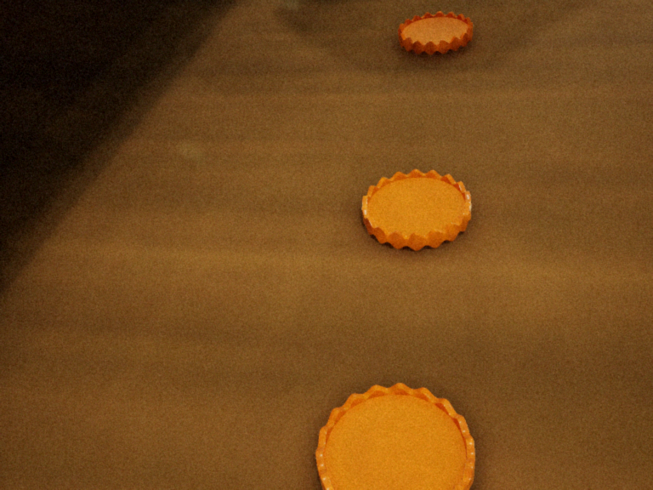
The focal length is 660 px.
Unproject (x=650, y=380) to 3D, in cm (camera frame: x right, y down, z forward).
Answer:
(7.1, 3.0, 14.5)

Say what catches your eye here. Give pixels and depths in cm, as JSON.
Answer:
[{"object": "orange disc", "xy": [407, 207], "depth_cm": 19.6}]

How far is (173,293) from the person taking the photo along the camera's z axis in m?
0.19

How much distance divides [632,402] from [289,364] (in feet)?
0.25

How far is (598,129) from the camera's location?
22.2 cm

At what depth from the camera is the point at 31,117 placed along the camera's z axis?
0.28m

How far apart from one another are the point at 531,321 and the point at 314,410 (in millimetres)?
58

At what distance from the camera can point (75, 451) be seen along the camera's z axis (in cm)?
15.1

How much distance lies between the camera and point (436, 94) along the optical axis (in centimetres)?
25.4

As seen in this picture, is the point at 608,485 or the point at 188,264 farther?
the point at 188,264

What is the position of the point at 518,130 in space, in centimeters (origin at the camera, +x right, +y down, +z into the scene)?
(6.6, -3.9, 22.8)

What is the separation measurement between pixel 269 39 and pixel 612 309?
214 millimetres

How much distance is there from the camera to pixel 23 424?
0.16 meters

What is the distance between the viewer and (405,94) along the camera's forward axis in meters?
0.26

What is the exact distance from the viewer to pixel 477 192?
20.4 centimetres

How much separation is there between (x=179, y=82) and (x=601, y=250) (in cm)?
19.3

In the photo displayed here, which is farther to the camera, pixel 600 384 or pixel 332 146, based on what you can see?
pixel 332 146
